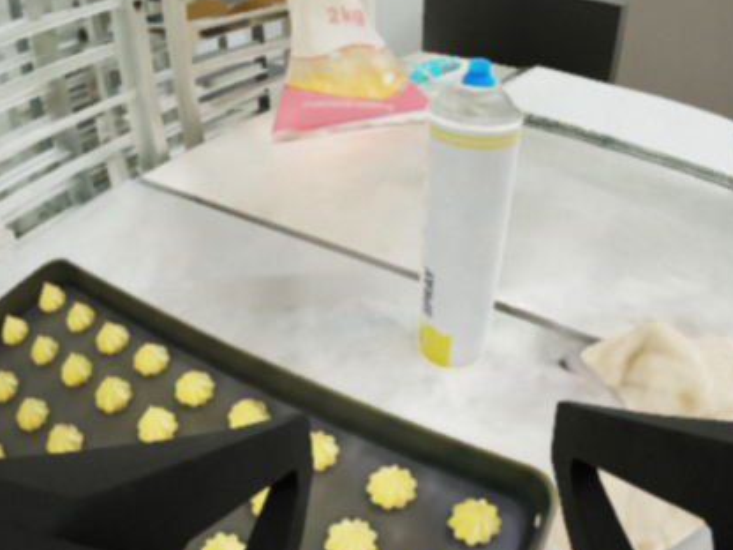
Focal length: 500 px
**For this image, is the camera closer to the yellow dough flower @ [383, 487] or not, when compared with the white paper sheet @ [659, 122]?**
yes

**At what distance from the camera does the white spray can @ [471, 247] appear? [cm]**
about 35.4 cm

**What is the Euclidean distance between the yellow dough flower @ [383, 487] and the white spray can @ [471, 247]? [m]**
about 0.180 m

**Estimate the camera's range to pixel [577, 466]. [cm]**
about 8.6 cm

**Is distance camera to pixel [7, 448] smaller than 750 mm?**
yes

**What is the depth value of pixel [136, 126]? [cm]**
about 78.7 cm

